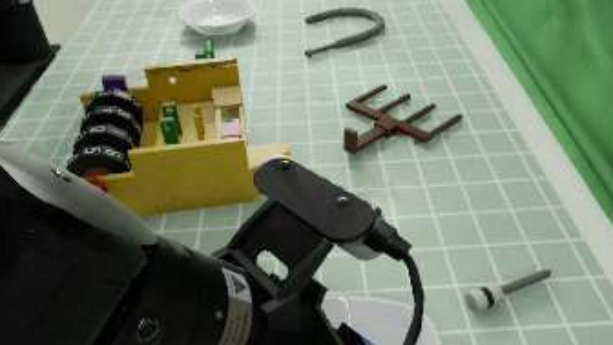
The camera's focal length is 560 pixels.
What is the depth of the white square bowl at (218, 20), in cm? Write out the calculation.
Actual span ≈ 12.3 cm
Opposite edges: (184, 22), (255, 11)
Apparent span = sqrt((255 - 184)^2 + (22 - 11)^2) = 72 px
Depth = focal length * actual span / apparent span = 560 * 12.3 / 72 = 95.7 cm
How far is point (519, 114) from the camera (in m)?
0.70
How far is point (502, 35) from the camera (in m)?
0.87
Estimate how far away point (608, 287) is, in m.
0.48
